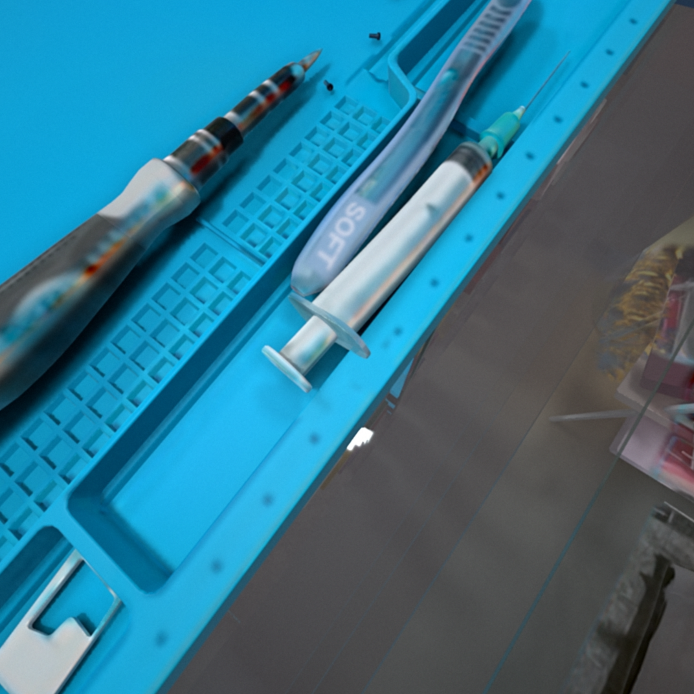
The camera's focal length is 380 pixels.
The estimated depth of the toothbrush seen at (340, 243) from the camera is 3.6 in.
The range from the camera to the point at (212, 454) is 3.9 in.
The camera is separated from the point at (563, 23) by 4.6 in.
